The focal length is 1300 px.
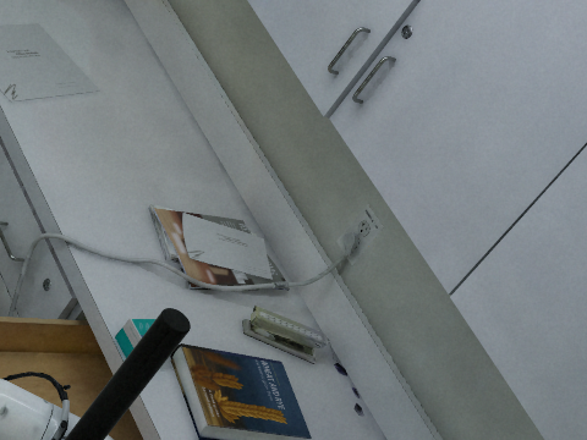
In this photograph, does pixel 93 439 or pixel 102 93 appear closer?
pixel 93 439

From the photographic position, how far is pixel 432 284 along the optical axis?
262.4cm

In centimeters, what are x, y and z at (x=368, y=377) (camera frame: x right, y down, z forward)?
(15.6, 32.7, 269.4)

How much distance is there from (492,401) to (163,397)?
2.094 feet

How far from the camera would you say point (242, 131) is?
3.045 meters

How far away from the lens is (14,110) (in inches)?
107.59

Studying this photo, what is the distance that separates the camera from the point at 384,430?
104.31 inches

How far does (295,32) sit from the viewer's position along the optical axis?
249.3cm

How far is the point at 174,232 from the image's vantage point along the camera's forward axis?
2697 millimetres

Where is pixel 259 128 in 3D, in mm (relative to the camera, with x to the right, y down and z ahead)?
(-79, -213, 3035)

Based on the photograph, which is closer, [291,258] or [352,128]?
[352,128]

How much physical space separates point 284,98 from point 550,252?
3.582 ft

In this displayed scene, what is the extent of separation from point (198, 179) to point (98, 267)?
20.76 inches

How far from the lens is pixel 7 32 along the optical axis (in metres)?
2.949

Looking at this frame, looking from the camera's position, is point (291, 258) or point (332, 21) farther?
point (291, 258)

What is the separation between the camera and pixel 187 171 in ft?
9.729

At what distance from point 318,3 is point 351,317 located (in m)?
0.686
